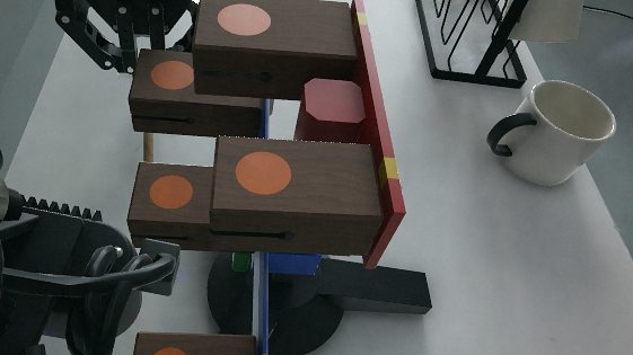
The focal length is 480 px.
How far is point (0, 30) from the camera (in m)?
1.641
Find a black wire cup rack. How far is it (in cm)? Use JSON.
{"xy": [517, 5], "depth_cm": 52.0}
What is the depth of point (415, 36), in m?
0.652
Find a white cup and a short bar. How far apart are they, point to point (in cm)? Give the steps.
White cup: at (532, 144), depth ≈ 49.1 cm
Short bar: at (334, 99), depth ≈ 23.2 cm
Difference in the image plane ≈ 23.1 cm
Depth difference = 49.1 - 23.2 = 25.9 cm
Straight-line distance = √(difference in the image plane² + depth difference²) = √(23.1² + 25.9²) = 34.7 cm
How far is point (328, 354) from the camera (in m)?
0.379
